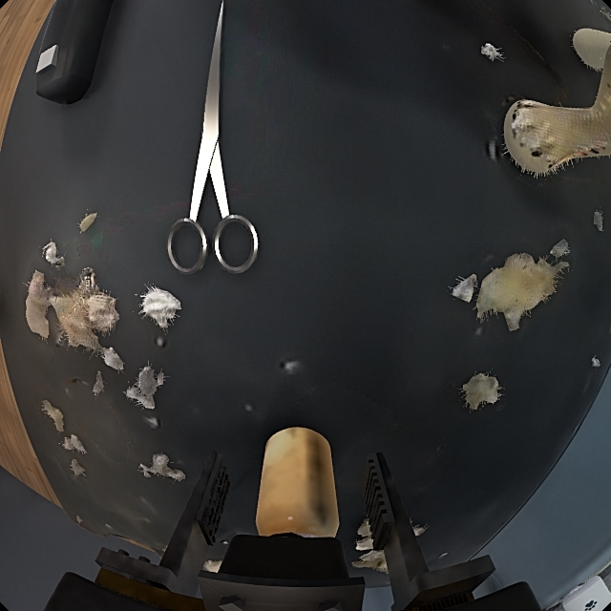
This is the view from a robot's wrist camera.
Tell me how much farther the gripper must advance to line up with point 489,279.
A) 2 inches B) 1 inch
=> A)
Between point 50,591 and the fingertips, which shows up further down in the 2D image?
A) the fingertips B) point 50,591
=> B)
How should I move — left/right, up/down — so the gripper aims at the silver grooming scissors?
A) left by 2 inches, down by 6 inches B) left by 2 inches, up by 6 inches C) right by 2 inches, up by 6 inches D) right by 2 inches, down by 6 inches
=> B)
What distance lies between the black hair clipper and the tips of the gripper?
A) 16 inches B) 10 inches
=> B)
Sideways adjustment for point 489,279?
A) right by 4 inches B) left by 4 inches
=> A)
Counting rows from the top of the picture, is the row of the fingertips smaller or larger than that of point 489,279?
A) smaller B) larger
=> B)
